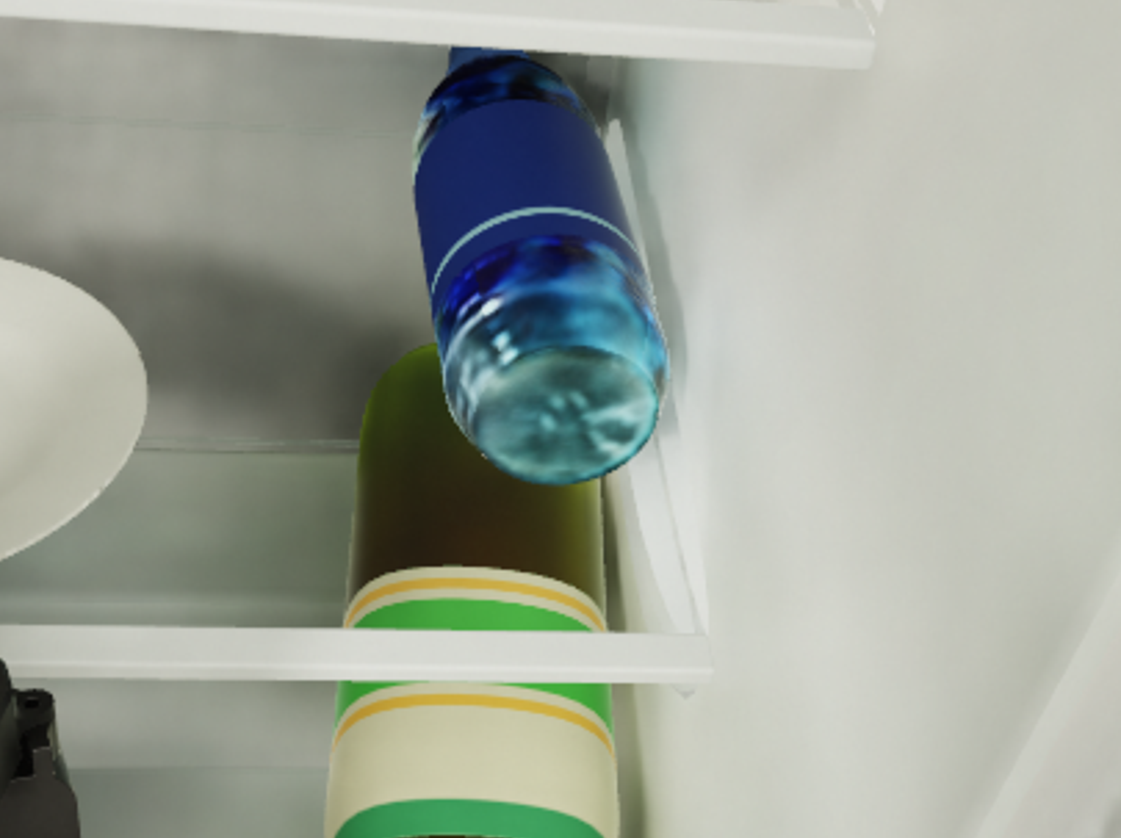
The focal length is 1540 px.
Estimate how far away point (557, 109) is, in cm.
52.4
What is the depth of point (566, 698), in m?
0.526
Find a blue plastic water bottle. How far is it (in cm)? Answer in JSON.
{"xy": [535, 164], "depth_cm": 49.5}
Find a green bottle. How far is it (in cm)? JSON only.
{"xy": [477, 814], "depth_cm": 48.9}
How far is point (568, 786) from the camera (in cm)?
50.3
